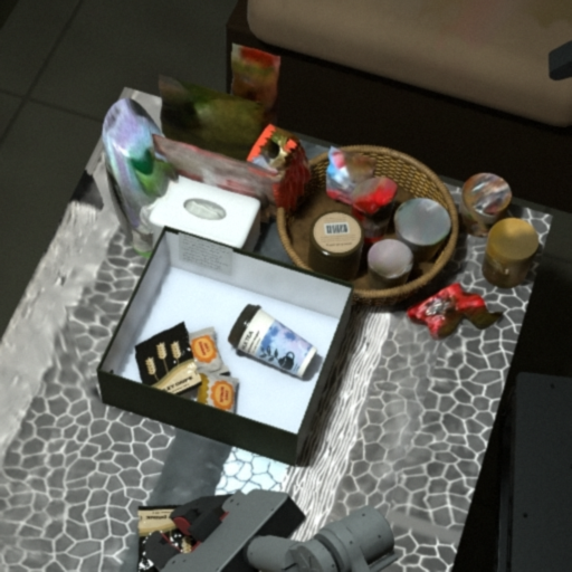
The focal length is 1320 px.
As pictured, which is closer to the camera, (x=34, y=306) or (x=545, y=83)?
(x=34, y=306)

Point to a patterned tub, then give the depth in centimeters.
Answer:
(485, 201), 228.3 centimeters

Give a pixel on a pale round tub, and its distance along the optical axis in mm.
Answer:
[420,229], 2239 mm

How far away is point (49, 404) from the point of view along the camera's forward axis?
2144 millimetres

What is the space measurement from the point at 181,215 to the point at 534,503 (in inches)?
29.55

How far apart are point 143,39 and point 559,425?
4.821ft

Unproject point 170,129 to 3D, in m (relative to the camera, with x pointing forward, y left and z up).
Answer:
(2.333, 0.205, 0.278)

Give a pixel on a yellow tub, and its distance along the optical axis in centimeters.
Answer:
(497, 266), 223.7 centimeters

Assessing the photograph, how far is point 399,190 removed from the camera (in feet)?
7.808

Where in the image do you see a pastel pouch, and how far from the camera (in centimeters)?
[130, 172], 226.2 centimeters

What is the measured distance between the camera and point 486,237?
2344 millimetres

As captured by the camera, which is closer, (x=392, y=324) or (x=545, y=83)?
(x=392, y=324)

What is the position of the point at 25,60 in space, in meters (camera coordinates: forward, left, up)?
(3.067, 0.608, 0.525)

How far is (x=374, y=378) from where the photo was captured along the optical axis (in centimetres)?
219.2

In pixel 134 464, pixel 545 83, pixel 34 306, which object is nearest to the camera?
pixel 134 464

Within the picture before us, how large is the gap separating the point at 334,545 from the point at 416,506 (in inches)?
20.59

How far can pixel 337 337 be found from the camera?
2.148m

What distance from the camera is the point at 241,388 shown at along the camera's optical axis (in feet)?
7.117

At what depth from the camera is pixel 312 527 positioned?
2053 mm

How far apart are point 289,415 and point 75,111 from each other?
1152 mm

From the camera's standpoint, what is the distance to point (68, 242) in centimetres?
230.6
